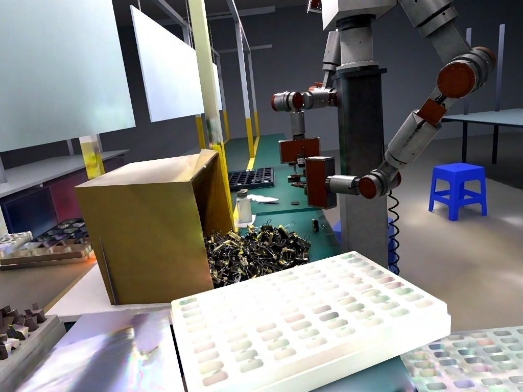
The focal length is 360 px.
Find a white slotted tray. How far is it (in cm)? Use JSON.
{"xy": [252, 324], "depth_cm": 69.6}
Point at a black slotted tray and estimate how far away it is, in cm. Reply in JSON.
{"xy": [239, 177], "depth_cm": 223.2}
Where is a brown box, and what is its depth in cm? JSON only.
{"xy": [141, 251], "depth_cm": 83.0}
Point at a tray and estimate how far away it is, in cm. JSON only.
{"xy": [55, 242], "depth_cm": 136.7}
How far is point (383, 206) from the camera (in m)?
1.23
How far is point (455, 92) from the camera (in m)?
0.72
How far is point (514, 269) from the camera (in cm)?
230.7
